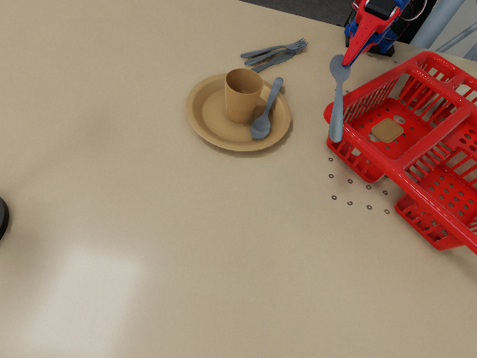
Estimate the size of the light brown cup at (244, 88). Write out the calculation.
Real span ≈ 7.9 cm
Edge pixels: (244, 68), (244, 122)
Apparent span = 122 - 68 = 54 px
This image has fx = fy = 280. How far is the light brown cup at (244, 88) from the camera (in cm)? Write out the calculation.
Depth = focal length × real span / apparent span = 280 × 7.9 / 54 = 41.0 cm
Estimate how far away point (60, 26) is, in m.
0.516
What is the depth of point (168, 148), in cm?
39.8
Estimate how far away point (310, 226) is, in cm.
35.7
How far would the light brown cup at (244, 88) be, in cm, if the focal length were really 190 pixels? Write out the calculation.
Depth = focal length × real span / apparent span = 190 × 7.9 / 54 = 27.8 cm
